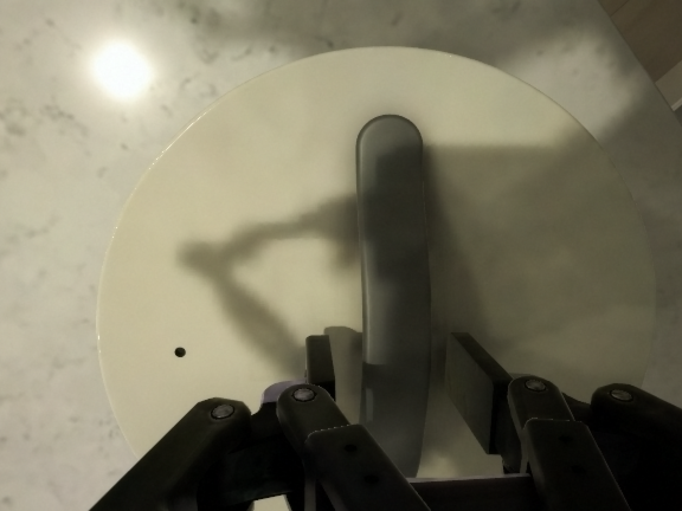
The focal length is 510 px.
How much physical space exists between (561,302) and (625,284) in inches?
0.93

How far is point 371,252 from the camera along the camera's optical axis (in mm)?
154

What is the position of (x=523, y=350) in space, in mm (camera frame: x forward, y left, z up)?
(186, -67, -35)

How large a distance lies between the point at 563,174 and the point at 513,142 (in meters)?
0.021

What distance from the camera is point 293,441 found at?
0.105 meters

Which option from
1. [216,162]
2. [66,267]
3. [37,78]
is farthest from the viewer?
[66,267]

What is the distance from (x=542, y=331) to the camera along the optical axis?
0.185 m

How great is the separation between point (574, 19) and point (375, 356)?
0.243 m

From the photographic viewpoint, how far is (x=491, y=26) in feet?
0.928

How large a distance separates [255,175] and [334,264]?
4.0cm

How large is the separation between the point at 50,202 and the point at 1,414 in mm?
139

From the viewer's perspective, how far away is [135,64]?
271 millimetres

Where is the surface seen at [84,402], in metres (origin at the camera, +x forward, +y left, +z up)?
(0.311, 0.160, -0.092)

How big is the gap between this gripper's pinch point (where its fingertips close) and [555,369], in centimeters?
6.7

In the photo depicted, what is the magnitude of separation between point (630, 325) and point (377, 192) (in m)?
0.108

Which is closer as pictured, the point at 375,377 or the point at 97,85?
the point at 375,377

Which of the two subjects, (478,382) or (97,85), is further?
(97,85)

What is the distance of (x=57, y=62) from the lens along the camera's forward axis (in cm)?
26.7

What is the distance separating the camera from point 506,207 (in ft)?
0.570

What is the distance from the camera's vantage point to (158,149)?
0.924ft

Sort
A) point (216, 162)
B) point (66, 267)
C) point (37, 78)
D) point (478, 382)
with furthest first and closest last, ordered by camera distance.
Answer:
1. point (66, 267)
2. point (37, 78)
3. point (216, 162)
4. point (478, 382)

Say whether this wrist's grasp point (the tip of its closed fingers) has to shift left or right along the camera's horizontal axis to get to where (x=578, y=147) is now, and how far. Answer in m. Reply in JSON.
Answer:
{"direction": "right", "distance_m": 0.064}

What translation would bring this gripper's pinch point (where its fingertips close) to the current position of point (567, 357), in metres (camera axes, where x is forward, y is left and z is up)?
(0.018, -0.068, -0.003)

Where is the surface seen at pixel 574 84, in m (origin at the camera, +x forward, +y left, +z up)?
(0.294, -0.134, 0.098)

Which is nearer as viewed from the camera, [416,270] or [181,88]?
[416,270]

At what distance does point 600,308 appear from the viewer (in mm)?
184

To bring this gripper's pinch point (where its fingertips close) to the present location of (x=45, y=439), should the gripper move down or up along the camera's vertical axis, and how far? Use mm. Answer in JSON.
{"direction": "down", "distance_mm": 82}
